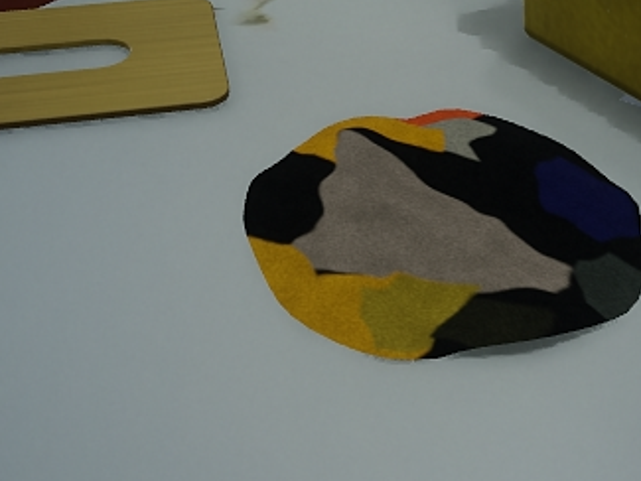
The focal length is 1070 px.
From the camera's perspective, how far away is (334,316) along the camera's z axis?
40.8 cm

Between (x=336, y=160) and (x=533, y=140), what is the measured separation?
0.094 m

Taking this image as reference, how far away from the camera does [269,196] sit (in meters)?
0.475

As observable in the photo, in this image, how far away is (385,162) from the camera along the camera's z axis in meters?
0.485

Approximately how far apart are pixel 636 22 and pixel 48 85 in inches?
11.54

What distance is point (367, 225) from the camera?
1.476ft

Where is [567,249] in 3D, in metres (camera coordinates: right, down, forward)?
(0.101, 0.004, 0.431)

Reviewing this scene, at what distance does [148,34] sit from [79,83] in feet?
0.202

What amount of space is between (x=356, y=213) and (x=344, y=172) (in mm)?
31

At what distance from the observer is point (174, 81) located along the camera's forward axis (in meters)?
0.556

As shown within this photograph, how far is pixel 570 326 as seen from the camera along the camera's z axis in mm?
394

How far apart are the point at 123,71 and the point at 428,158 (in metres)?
0.175

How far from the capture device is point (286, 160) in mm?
498

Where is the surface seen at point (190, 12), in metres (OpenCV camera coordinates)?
(-0.073, -0.129, 0.622)

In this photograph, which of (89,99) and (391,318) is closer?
(391,318)

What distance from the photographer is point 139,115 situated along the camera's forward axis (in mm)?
537

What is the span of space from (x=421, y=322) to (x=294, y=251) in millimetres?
68

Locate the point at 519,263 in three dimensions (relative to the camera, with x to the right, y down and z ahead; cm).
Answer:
(7.9, 0.9, 42.2)

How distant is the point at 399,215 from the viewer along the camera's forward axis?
456 mm
